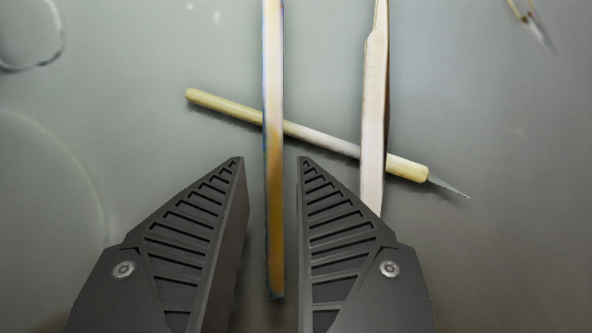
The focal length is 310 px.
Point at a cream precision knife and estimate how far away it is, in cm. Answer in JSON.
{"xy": [203, 96], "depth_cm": 12.7}
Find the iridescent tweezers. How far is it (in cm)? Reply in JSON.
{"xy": [276, 55], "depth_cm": 12.9}
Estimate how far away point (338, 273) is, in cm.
7.2
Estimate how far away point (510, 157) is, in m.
0.151
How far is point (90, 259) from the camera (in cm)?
12.9
